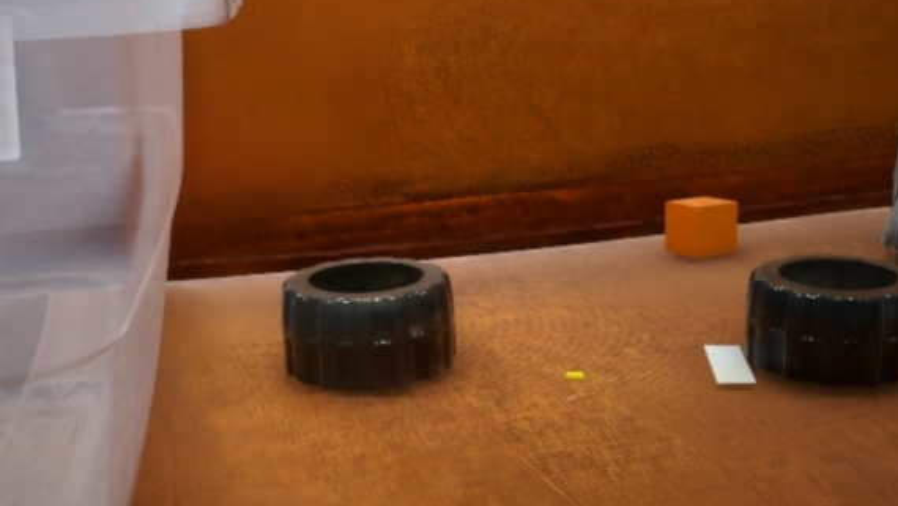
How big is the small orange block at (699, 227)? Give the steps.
Physical span ≈ 3.5 cm
Opposite edges: (664, 227), (736, 227)
Apparent span = 736 − 664 = 72 px
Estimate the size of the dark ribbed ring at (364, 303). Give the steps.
Physical span ≈ 5.9 cm
Opposite edges: (282, 329), (453, 319)
Apparent span = √((453 − 282)² + (329 − 319)²) = 171 px
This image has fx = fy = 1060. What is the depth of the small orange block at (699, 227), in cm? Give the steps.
Distance from the camera = focal length × physical span / apparent span = 1060 × 3.5 / 72 = 51.5 cm
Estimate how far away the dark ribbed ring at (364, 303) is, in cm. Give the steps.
Distance from the camera = focal length × physical span / apparent span = 1060 × 5.9 / 171 = 36.6 cm
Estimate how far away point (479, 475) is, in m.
0.29
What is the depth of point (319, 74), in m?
0.52
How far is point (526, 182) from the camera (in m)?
0.56
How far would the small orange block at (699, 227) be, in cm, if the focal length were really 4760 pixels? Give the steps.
Distance from the camera = focal length × physical span / apparent span = 4760 × 3.5 / 72 = 231.4 cm
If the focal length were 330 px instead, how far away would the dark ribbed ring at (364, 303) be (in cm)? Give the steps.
Distance from the camera = focal length × physical span / apparent span = 330 × 5.9 / 171 = 11.4 cm
